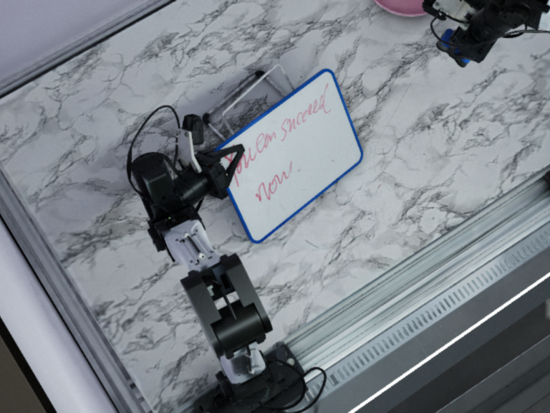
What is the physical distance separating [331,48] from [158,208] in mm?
588

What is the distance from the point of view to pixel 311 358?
73.49 inches

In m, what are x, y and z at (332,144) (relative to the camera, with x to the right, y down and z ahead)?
(0.109, -0.117, 1.930)

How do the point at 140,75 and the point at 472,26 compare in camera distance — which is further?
the point at 140,75

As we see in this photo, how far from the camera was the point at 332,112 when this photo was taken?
1913 millimetres

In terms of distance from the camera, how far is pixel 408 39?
2.073 m

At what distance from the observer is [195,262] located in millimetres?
1506

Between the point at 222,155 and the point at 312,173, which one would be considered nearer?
the point at 222,155

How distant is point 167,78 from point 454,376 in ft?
3.718

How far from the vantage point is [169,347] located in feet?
6.126

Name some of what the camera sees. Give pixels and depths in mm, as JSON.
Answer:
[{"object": "whiteboard stand", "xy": [257, 73], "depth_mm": 2030}]

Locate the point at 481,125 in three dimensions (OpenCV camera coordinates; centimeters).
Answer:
(40.9, -15.9, 201.5)

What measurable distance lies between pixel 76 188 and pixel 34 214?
9.2 cm

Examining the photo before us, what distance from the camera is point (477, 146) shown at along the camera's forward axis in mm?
2001

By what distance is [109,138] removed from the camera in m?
1.992

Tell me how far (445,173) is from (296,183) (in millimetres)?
303

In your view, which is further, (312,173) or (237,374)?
(312,173)

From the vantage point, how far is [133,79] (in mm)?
2033
